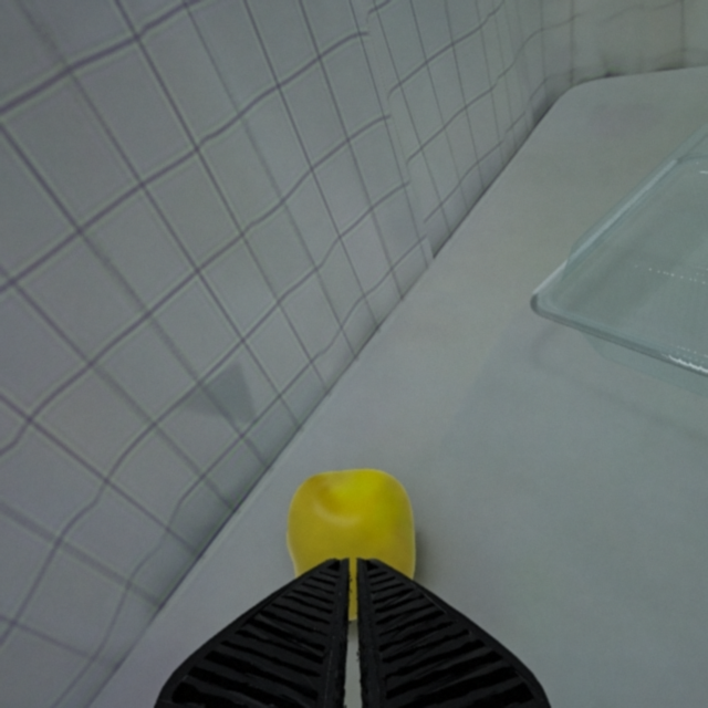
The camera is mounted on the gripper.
Please report the distance between the lens and the spot at pixel (685, 459). (in cm) Leave out the unit. 30.1
Depth to the spot at pixel (283, 522), please. (in cm) Leave out the unit. 36.6
Need to know if the spot at pixel (550, 337) is further from the camera than the spot at pixel (637, 615). Write 1 for yes and 0 for no. 1
